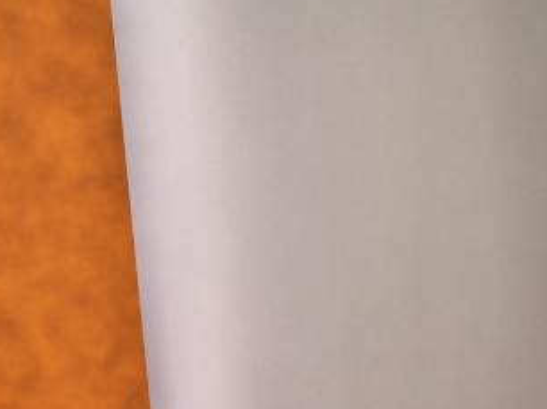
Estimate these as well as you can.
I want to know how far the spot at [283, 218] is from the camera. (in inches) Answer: Estimated at 2.5 in.
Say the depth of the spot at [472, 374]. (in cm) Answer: 6.4 cm, roughly.
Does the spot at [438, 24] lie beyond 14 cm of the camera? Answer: Nope
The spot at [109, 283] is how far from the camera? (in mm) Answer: 94 mm.
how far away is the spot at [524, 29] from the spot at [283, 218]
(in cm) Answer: roughly 1.6 cm
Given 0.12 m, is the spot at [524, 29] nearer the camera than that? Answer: Yep
